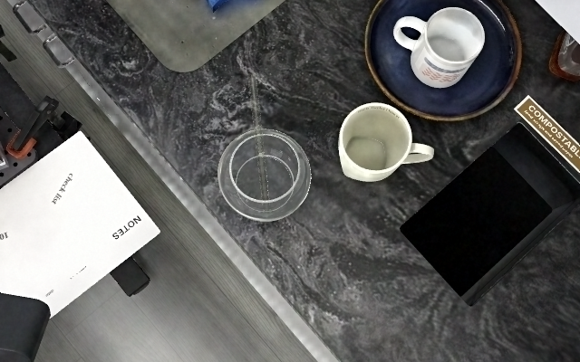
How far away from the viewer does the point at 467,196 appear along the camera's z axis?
1.72 meters

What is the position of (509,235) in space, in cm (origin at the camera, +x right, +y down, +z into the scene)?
(50.3, 12.6, 167.5)

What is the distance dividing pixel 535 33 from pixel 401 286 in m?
0.43

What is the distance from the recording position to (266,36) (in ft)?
3.53

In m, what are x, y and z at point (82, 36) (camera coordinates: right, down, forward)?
(-0.303, -0.211, 1.066)

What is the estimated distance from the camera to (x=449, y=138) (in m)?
1.05

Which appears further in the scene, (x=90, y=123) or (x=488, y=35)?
(x=90, y=123)

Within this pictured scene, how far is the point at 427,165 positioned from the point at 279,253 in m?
0.25

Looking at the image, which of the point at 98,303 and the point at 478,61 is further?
the point at 98,303

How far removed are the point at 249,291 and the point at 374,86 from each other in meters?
0.92

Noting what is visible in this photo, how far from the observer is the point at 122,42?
106.6 cm

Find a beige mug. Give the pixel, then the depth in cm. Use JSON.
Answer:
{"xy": [388, 135], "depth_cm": 94.6}

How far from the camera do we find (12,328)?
0.48 m

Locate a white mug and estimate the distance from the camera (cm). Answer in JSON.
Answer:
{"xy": [443, 48], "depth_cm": 106.1}

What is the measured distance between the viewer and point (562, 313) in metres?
1.00

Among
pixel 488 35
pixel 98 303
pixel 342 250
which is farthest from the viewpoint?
pixel 98 303

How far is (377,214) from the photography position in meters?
1.02

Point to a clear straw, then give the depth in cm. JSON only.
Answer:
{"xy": [253, 85], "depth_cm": 88.8}

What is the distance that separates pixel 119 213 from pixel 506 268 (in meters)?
0.58

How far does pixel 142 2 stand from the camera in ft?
4.06
